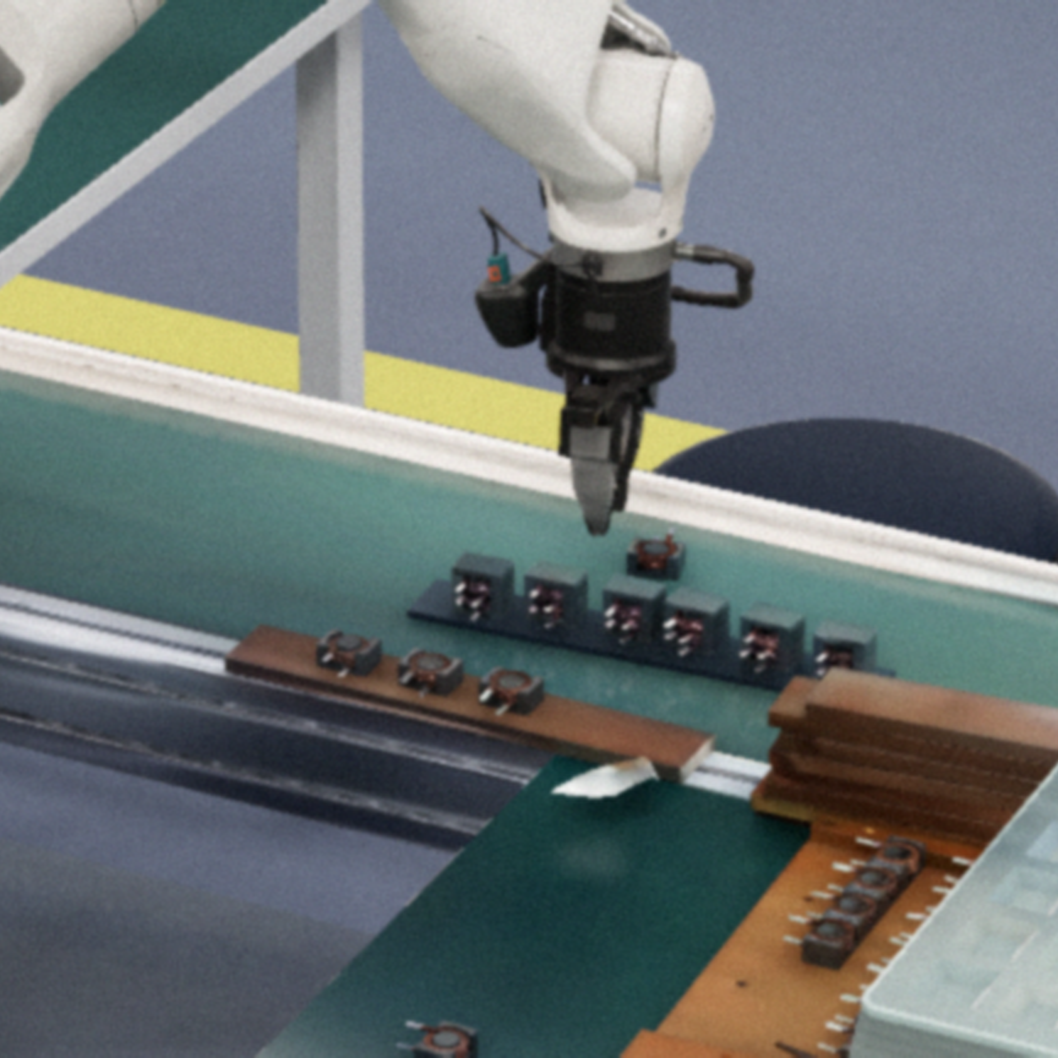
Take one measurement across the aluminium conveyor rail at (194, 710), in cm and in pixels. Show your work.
Real size ≈ 9.6 cm
Edge pixels: (176, 785), (214, 634)
Size in the image = √((214 - 176)² + (785 - 634)²) = 156 px
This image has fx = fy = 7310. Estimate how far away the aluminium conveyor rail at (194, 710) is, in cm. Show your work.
Distance = focal length × real size / size in the image = 7310 × 9.6 / 156 = 449.8 cm
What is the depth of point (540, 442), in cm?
634.1
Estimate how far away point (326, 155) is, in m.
5.478
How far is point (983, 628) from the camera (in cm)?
445.0
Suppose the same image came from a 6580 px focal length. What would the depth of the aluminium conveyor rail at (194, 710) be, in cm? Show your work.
Distance = focal length × real size / size in the image = 6580 × 9.6 / 156 = 404.9 cm
